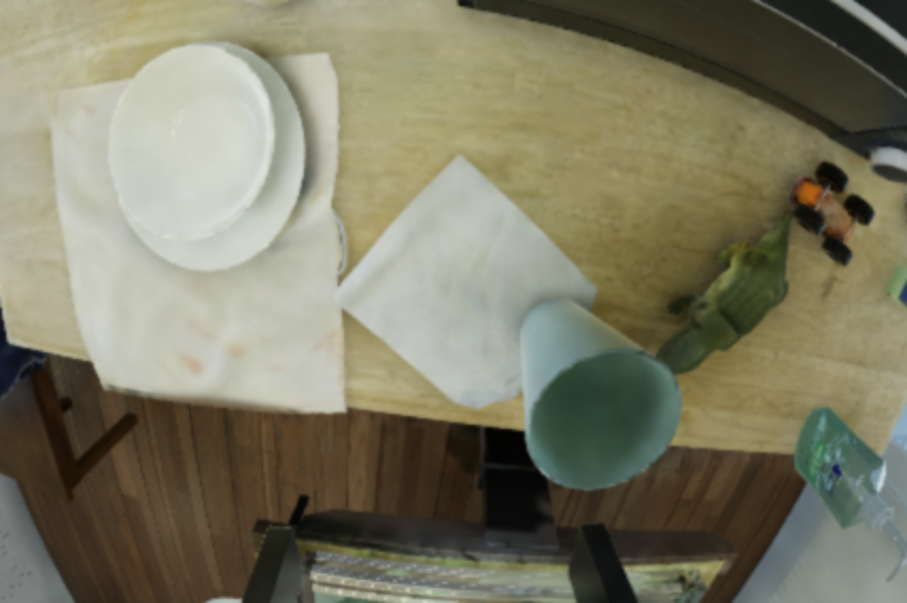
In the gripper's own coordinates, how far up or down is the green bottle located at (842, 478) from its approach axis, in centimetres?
The up/down offset of the green bottle located at (842, 478) from the tool axis, in gripper coordinates, is 11.0 centimetres down.
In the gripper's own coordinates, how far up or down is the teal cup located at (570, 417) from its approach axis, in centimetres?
The up/down move of the end effector in its own frame that lines it up with the teal cup located at (570, 417) is 5.4 centimetres down.
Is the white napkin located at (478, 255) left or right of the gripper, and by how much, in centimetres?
It's 3.9 centimetres to the right.
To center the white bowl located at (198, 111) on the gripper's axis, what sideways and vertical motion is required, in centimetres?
Shift 16.8 centimetres to the left and 15.4 centimetres up.
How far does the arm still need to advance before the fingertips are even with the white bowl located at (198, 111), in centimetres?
Something like 24.3 centimetres.
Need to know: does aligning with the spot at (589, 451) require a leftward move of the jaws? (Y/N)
N
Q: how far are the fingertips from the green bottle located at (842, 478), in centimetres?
That's about 39.6 centimetres.
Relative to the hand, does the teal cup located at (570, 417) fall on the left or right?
That's right.
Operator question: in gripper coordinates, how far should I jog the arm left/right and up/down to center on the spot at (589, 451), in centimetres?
To center the spot at (589, 451) on the tool axis, the gripper moves 10.1 centimetres to the right and 6.0 centimetres down.
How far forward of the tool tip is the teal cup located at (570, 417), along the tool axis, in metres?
Approximately 0.165 metres.
